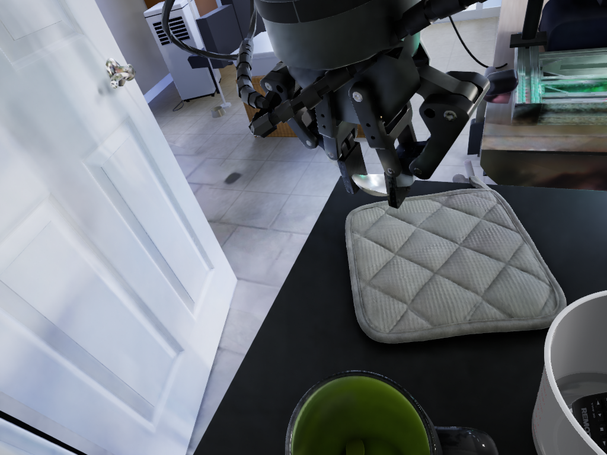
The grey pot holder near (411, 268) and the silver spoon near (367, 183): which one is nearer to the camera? silver spoon
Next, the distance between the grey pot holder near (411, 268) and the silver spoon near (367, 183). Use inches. 6.5
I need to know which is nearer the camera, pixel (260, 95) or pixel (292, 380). pixel (260, 95)
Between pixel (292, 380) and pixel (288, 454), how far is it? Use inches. 5.8
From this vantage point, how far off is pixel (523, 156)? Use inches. 25.4
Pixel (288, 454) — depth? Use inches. 8.2
